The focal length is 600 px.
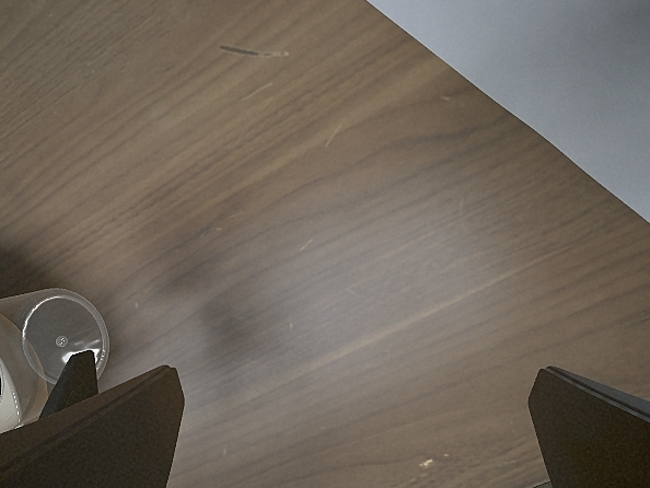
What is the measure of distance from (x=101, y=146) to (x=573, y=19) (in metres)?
0.257

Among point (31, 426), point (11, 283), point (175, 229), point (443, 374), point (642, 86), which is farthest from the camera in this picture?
point (11, 283)

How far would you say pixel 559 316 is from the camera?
301 mm

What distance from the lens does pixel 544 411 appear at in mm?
108

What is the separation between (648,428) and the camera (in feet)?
0.244

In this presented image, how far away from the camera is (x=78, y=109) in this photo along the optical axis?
0.341 metres

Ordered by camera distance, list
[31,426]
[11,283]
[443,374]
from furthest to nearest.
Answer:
[11,283] > [443,374] > [31,426]

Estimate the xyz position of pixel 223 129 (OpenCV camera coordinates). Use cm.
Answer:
(-5.5, -6.2, 32.5)

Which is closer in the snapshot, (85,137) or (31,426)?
(31,426)

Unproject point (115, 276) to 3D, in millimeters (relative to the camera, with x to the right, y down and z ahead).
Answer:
(-123, 19, 350)

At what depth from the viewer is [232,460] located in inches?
13.78

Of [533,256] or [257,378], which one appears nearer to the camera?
[533,256]

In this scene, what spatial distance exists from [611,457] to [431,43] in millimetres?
248

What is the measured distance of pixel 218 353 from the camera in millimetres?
343

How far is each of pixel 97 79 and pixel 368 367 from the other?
0.220 meters

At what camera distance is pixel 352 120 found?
1.016 feet

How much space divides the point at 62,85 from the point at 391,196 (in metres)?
0.197

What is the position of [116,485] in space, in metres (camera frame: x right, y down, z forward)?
(-0.029, 0.034, 0.083)

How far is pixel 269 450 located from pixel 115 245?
14.9 centimetres

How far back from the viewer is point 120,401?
0.278 ft

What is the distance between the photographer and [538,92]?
0.944 ft

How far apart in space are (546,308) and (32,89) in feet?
1.014

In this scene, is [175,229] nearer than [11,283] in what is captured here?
Yes
